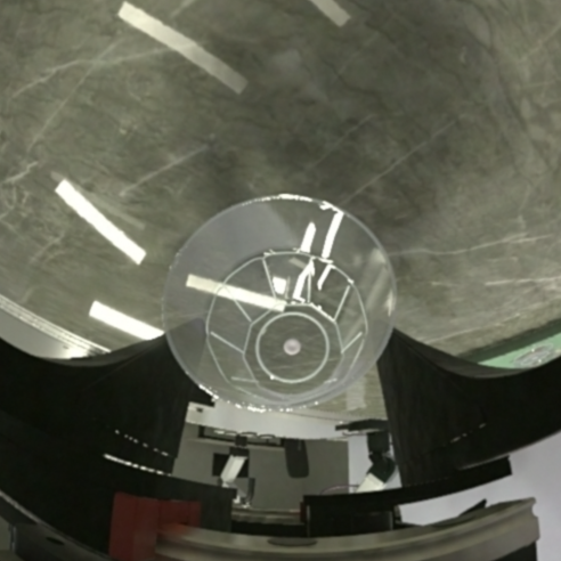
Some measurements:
distance from camera to the spot at pixel (354, 147)? Answer: 97mm from the camera.
Report the depth value at the clear glass at pixel (328, 311). Answer: 171mm.
What's the camera depth reading for the spot at pixel (139, 423)? Answer: About 81mm.
Need the closer of the spot at pixel (427, 299) and the spot at pixel (275, 156) to the camera. Answer: Closer: the spot at pixel (275, 156)
Tell me if the spot at pixel (286, 415) is farther away than the spot at pixel (419, 422). Answer: Yep.
what's the real distance the clear glass at pixel (328, 311) to the spot at pixel (419, 422) Answer: About 97mm apart.
